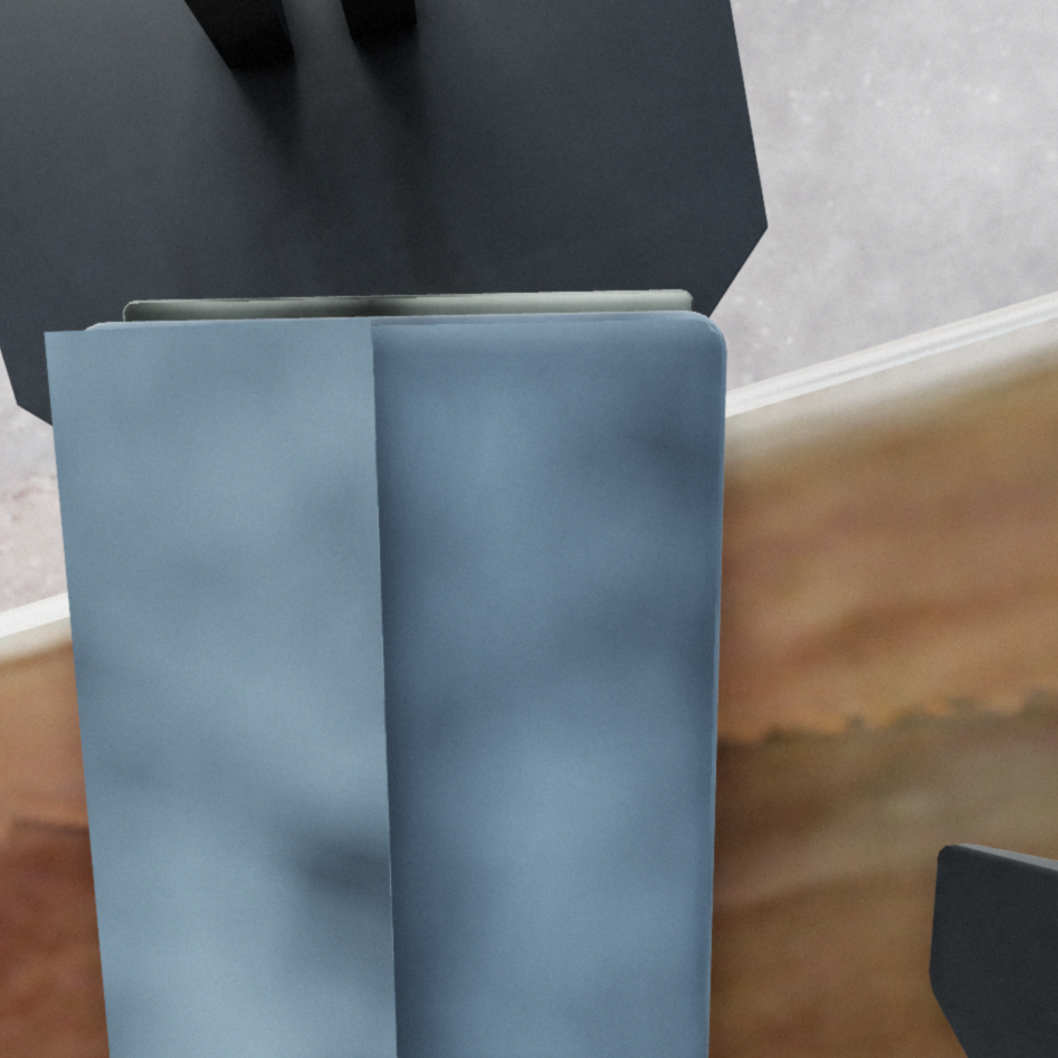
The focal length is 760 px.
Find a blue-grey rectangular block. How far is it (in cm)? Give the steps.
Pixel: (370, 717)
Opposite edges: (75, 673), (718, 673)
Apparent size = 718 - 75 = 643 px
Physical size ~ 5.0 cm
Distance from the camera = focal length * physical size / apparent size = 760 * 5.0 / 643 = 5.9 cm
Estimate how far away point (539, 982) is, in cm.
6.3
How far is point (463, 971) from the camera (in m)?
0.063
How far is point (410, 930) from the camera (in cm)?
6.2
